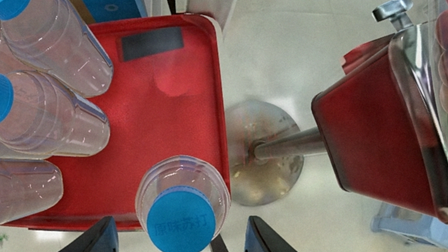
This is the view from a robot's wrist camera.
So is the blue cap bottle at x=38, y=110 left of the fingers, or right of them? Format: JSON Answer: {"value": "left"}
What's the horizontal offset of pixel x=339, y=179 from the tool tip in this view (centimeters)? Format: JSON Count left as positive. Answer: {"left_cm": -19}
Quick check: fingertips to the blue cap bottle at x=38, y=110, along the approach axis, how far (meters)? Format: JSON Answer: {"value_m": 0.08}
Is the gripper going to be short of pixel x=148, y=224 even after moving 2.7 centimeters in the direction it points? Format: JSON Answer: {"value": false}
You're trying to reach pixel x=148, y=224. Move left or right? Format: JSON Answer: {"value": "left"}
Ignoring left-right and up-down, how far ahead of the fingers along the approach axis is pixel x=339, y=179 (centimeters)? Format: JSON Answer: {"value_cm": 18}
